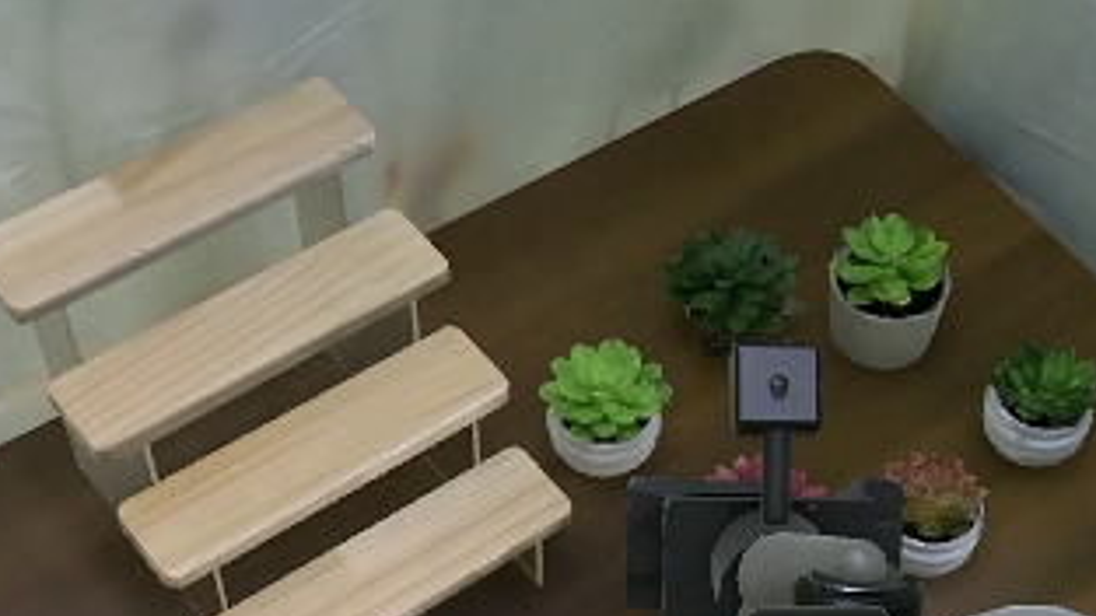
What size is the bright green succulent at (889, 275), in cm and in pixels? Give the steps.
Actual size ≈ 8.7 cm
Opposite edges: (889, 217), (889, 367)
Apparent size = 367 − 217 = 150 px
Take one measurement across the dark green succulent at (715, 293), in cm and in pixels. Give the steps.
Actual size ≈ 7.5 cm
Opposite edges: (669, 300), (798, 281)
Apparent size = √((798 − 669)² + (300 − 281)²) = 130 px
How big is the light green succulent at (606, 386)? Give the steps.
Actual size ≈ 7.6 cm
Opposite edges: (578, 472), (622, 340)
Apparent size = √((622 − 578)² + (472 − 340)²) = 139 px
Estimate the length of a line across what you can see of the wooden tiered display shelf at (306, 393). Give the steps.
Actual size ≈ 18.9 cm
Opposite edges: (108, 503), (417, 332)
Apparent size = √((417 − 108)² + (503 − 332)²) = 353 px
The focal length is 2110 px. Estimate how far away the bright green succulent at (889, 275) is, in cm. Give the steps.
Distance = focal length × actual size ÷ apparent size = 2110 × 8.7 ÷ 150 = 122.4 cm
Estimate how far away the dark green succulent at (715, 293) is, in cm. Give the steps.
Distance = focal length × actual size ÷ apparent size = 2110 × 7.5 ÷ 130 = 121.7 cm
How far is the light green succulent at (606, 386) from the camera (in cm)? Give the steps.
Distance = focal length × actual size ÷ apparent size = 2110 × 7.6 ÷ 139 = 115.4 cm
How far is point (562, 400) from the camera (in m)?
1.142
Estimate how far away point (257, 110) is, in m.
1.055
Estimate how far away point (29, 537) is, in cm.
111.9
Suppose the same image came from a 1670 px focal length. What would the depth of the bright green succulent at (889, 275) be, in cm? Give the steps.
Distance = focal length × actual size ÷ apparent size = 1670 × 8.7 ÷ 150 = 96.9 cm
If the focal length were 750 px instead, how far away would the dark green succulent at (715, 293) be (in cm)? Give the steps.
Distance = focal length × actual size ÷ apparent size = 750 × 7.5 ÷ 130 = 43.3 cm
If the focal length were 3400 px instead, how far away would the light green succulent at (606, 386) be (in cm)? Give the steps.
Distance = focal length × actual size ÷ apparent size = 3400 × 7.6 ÷ 139 = 185.9 cm
